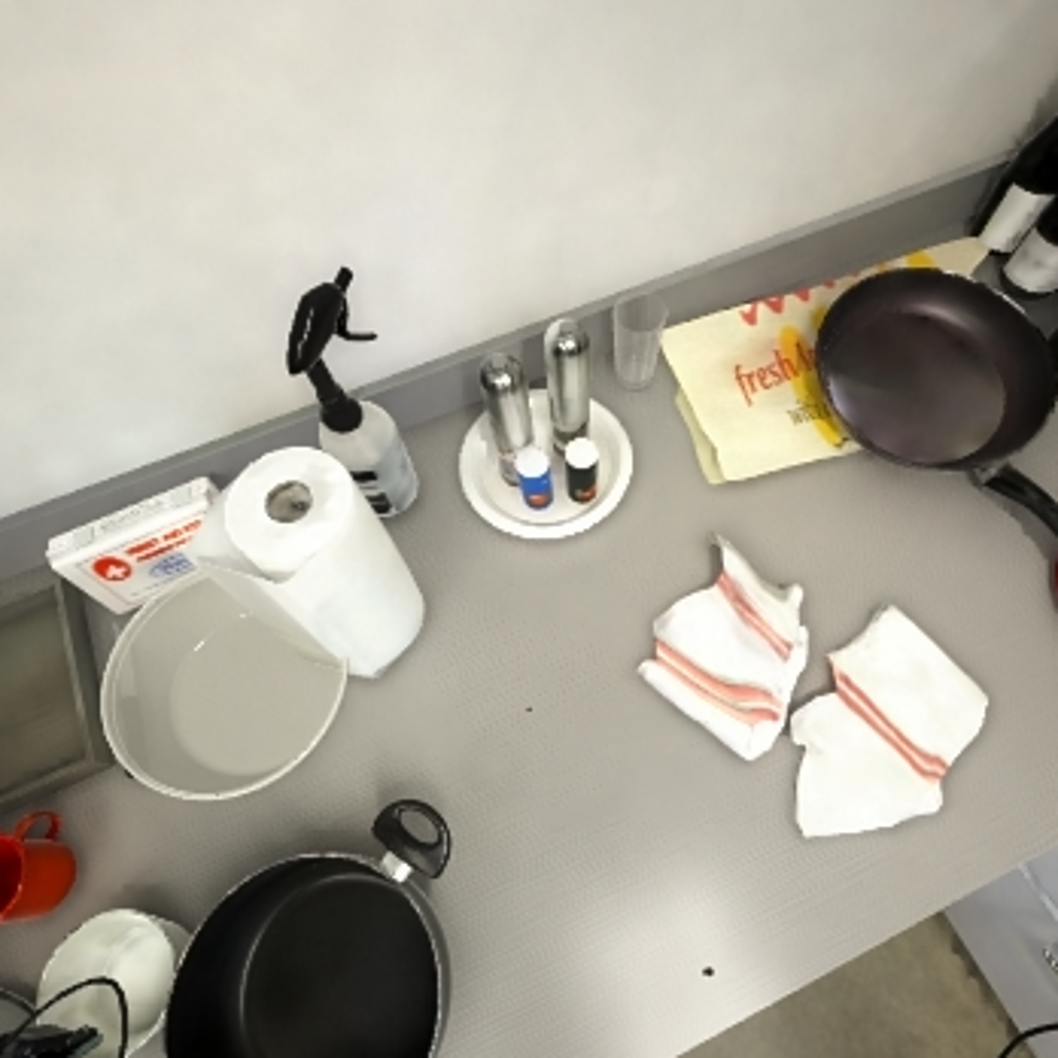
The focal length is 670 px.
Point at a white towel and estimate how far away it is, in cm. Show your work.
Pixel: (883, 722)
Opposite edges: (796, 822), (951, 661)
Size in the image = √((951 - 796)² + (822 - 661)²) = 223 px
True size ≈ 25.9 cm
Depth = focal length · true size / size in the image = 670 · 25.9 / 223 = 77.8 cm
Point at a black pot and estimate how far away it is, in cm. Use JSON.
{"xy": [269, 971], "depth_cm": 68.9}
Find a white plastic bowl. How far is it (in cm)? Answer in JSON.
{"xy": [174, 709], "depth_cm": 79.7}
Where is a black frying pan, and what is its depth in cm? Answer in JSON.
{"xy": [907, 381], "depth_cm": 93.2}
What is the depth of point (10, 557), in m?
0.842
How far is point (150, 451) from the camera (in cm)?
81.8
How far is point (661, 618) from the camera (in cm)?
81.1
